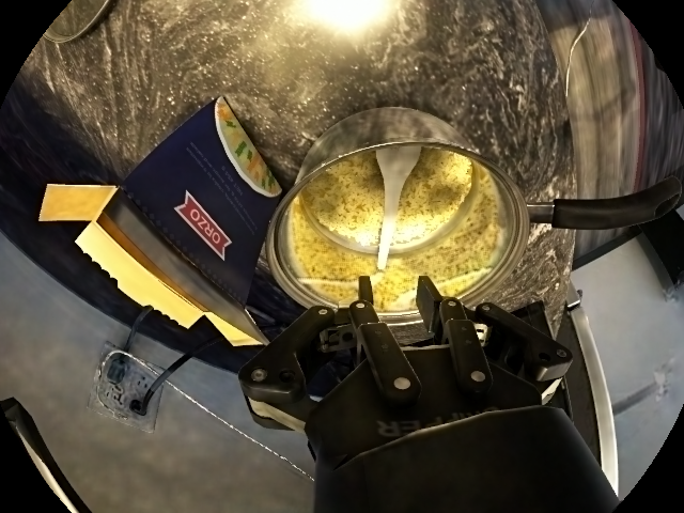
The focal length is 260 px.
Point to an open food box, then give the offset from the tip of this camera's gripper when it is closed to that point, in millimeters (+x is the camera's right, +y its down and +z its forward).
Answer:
(167,223), offset (-120, -37, -64)

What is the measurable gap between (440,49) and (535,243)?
0.271 m

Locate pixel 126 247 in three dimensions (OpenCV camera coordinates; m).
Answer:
(-0.130, -0.005, 0.116)

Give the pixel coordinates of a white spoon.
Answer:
(388, 158)

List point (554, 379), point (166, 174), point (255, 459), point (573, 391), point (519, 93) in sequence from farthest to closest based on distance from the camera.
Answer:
point (573, 391) → point (255, 459) → point (519, 93) → point (166, 174) → point (554, 379)

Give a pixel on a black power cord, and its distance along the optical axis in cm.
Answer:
(134, 404), 23.9 cm

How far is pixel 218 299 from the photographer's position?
0.118 meters

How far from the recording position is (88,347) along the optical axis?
0.760 ft

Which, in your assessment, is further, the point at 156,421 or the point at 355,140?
the point at 156,421

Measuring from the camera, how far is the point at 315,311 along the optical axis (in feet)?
0.388

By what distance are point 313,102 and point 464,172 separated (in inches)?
5.32

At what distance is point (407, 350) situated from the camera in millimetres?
95

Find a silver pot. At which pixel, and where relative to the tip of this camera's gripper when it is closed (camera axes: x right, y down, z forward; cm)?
[313,274], offset (-5.8, -0.6, 4.9)

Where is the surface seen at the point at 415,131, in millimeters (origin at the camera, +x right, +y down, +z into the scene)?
(38, -64, 118)

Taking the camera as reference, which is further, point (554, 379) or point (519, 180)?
point (519, 180)

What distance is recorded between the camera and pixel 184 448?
0.283 meters

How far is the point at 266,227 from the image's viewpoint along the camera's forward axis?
0.199m

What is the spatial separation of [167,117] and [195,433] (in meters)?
0.459

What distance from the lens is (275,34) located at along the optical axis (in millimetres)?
127

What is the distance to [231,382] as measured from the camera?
0.420 m

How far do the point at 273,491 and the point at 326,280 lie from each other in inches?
19.18
